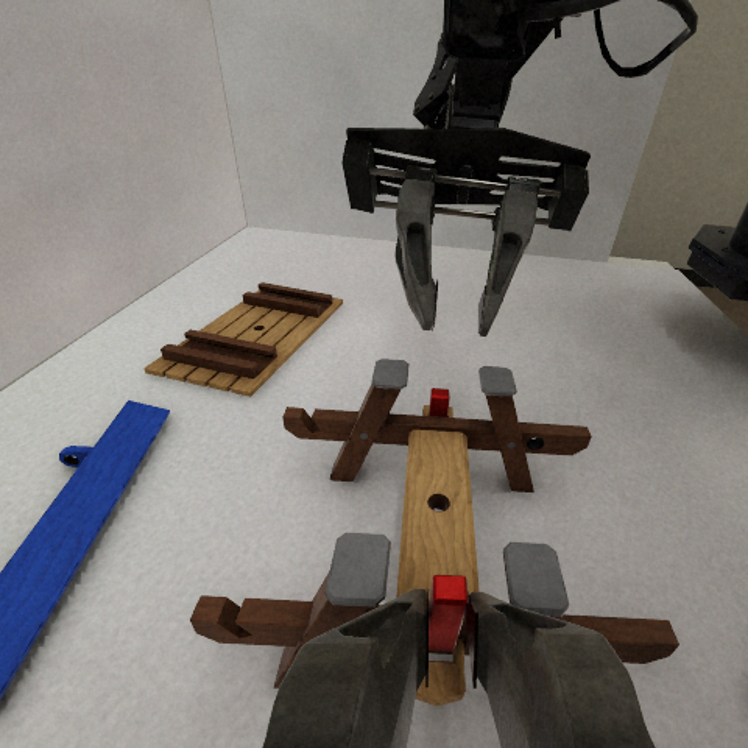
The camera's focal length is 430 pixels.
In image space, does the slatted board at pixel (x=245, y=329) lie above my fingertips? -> yes
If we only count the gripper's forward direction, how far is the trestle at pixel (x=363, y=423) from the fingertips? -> 11.2cm
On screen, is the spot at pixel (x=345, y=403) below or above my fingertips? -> above
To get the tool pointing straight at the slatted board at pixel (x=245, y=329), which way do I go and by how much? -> 19.4cm left and 12.6cm up
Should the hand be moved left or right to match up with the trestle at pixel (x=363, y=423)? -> left
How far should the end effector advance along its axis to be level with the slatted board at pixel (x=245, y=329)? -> 28.5cm
